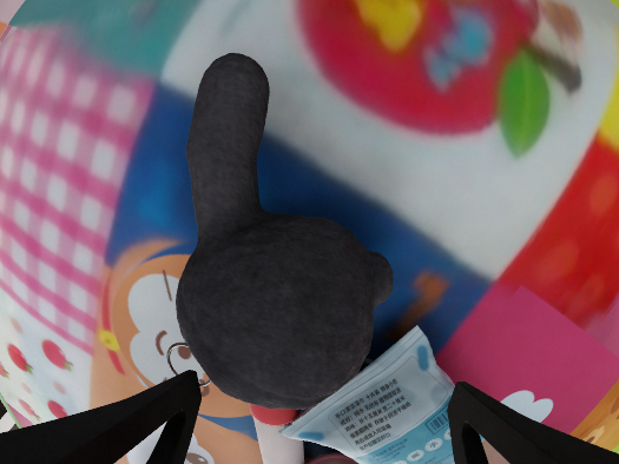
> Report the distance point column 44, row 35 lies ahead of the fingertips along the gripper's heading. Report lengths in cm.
6.6cm
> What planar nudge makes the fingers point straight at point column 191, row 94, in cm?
6.2cm to the left and 10.5cm up
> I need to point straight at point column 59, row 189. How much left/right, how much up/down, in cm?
15.2cm to the left and 6.6cm up
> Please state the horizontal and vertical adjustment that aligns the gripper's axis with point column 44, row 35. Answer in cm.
17.4cm to the left and 16.6cm up
